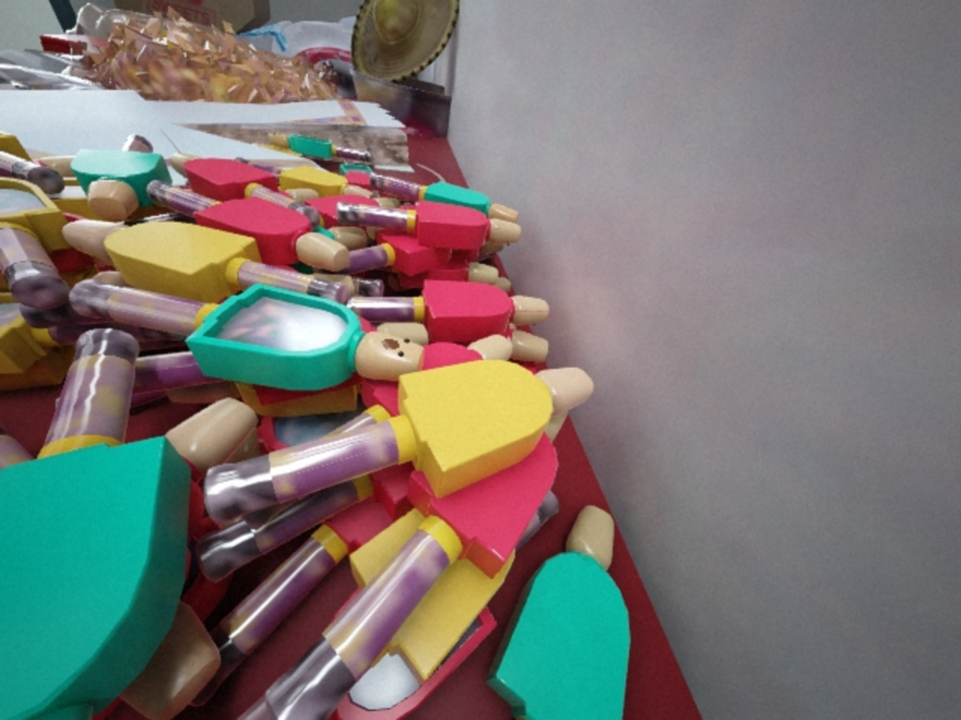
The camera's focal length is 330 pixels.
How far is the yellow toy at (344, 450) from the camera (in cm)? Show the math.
Physical span ≈ 16.7 cm
Opposite edges: (205, 477), (573, 407)
Apparent span = √((573 - 205)² + (477 - 407)²) = 375 px
Depth = focal length × physical span / apparent span = 330 × 16.7 / 375 = 14.7 cm
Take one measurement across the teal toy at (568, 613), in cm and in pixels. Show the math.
Physical span ≈ 6.0 cm
Opposite edges: (515, 608), (628, 620)
Apparent span = √((628 - 515)² + (620 - 608)²) = 114 px
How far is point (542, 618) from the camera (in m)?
0.17
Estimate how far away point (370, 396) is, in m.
0.20
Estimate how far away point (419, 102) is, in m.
1.06
